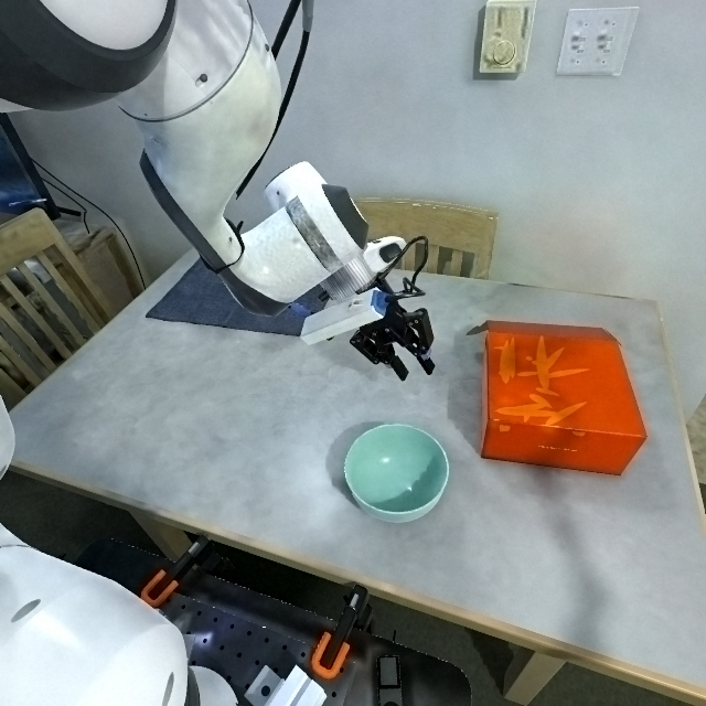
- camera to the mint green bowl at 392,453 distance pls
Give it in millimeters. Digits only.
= 731
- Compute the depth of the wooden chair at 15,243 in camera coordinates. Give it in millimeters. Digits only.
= 1222
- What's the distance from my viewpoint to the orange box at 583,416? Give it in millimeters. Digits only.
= 657
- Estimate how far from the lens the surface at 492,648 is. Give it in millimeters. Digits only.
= 1186
